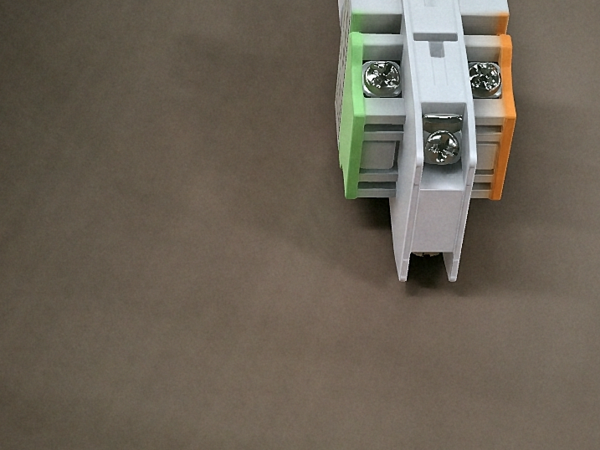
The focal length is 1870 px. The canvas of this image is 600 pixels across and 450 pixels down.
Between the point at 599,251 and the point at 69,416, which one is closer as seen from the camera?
the point at 69,416

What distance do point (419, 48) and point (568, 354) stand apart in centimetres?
6.1

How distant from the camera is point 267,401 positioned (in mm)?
327

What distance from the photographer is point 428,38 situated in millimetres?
334

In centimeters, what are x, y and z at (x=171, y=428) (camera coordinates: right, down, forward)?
(-2.2, 3.5, 32.2)

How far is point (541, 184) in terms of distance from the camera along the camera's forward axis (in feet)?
1.20

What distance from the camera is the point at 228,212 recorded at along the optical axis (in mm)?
355

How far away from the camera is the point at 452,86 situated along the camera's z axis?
1.061 feet

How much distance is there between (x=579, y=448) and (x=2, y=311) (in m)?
0.10

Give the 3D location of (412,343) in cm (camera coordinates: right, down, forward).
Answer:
(2.0, 2.1, 33.7)

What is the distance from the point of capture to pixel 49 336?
1.094 feet

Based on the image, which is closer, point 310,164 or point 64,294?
point 64,294

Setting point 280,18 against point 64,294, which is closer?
point 64,294

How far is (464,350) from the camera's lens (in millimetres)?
336

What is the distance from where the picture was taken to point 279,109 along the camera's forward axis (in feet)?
1.23

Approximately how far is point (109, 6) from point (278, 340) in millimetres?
94

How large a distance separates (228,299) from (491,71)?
0.06 m

